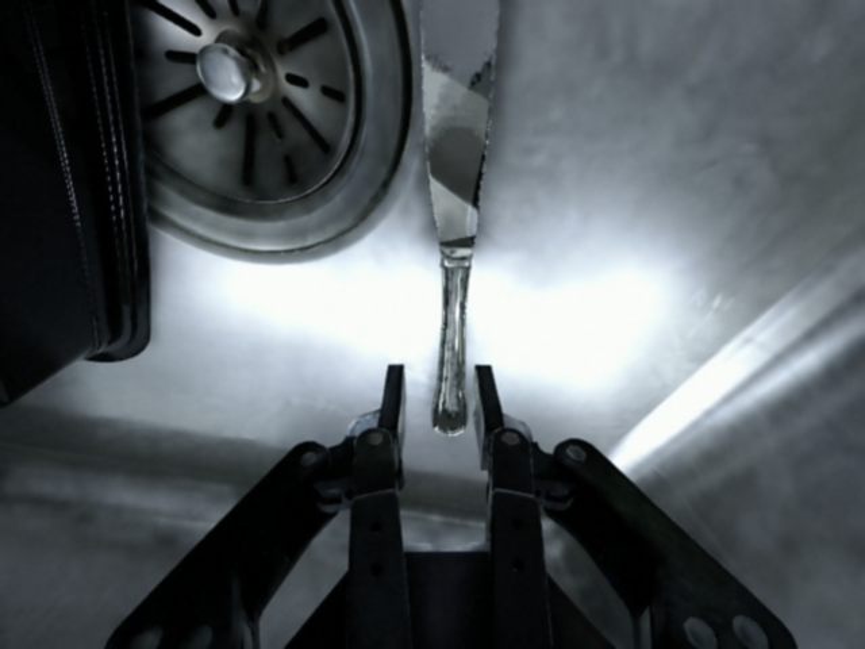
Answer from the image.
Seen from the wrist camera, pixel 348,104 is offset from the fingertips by 3.1 cm left.
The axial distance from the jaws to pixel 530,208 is 0.7 cm.
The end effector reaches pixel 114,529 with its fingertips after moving 21.9 cm left, 14.0 cm down and 1.5 cm forward.
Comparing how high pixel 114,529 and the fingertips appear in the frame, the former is lower.
